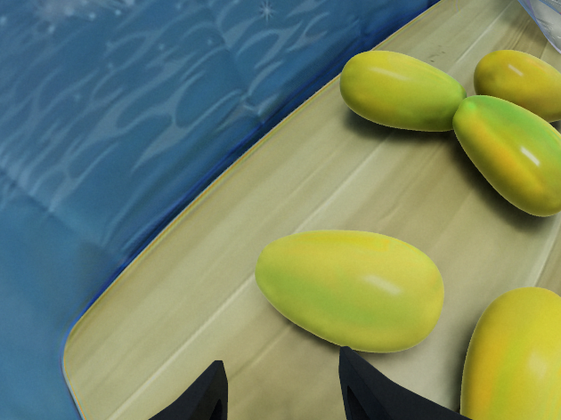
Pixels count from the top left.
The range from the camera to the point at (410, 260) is 14.1cm.
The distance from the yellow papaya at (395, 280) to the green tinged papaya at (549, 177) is 12.7cm.
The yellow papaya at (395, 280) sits 13.5cm from the camera.
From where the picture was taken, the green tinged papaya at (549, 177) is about 14.2cm away.
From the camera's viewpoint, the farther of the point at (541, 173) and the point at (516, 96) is the point at (516, 96).
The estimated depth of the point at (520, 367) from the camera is 9.4cm.
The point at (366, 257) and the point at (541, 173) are 13.0cm apart.
